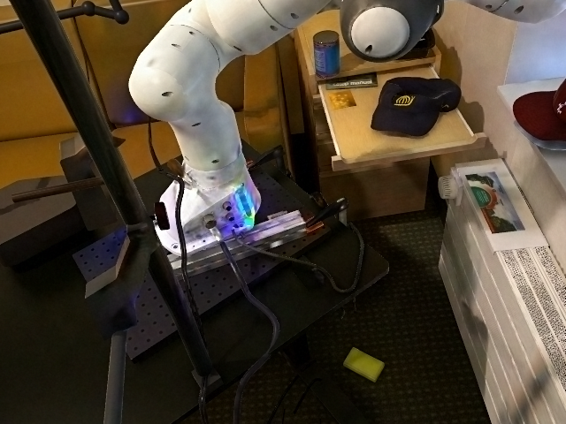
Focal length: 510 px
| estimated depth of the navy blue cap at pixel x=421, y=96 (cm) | 132 |
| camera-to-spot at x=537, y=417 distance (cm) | 102 |
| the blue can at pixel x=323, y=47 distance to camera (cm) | 142 |
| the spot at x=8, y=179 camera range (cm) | 178 |
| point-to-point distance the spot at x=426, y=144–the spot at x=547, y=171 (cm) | 30 |
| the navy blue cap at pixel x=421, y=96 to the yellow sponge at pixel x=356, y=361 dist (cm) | 85 |
